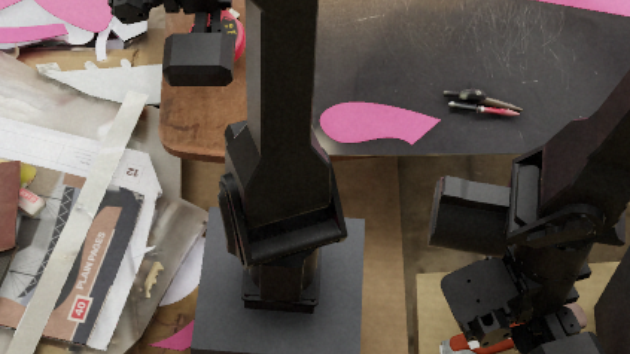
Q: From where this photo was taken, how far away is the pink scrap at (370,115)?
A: 1045 mm
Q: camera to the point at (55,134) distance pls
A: 1134 mm
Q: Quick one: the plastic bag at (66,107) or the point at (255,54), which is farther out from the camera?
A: The plastic bag at (66,107)
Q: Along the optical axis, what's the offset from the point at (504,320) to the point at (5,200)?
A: 171 mm
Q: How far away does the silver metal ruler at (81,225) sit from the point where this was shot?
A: 1068 mm
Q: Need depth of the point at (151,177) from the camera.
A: 1110 mm
